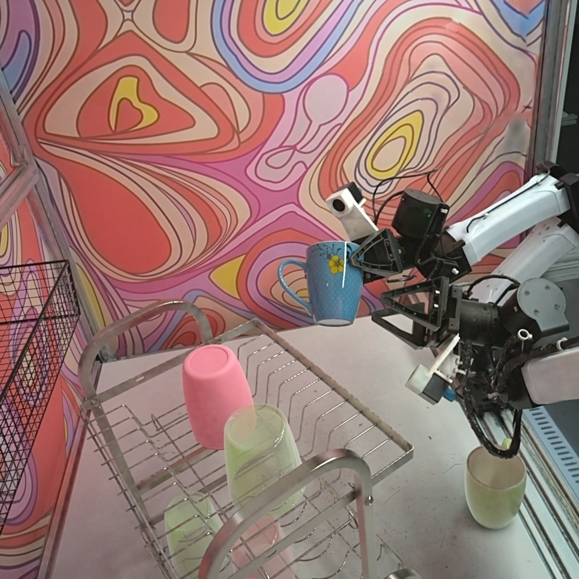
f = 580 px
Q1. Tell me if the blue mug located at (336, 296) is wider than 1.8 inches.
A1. Yes.

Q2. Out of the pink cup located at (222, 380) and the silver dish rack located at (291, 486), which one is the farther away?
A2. The pink cup.

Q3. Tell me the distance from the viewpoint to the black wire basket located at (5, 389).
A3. 20.5 inches.

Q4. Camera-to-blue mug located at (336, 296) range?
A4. 29.5 inches.

